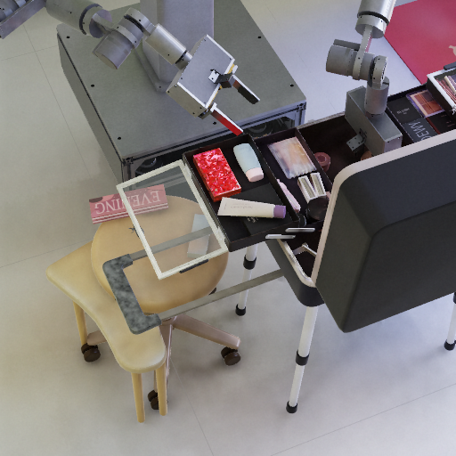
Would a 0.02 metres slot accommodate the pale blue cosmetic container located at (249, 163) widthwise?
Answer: no
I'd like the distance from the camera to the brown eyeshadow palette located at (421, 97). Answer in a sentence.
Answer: The z-distance from the camera to the brown eyeshadow palette located at (421, 97) is 2.34 metres.
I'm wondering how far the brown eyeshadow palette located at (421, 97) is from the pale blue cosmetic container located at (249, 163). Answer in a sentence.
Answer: Measured point to point, the pale blue cosmetic container located at (249, 163) and the brown eyeshadow palette located at (421, 97) are 0.47 metres apart.
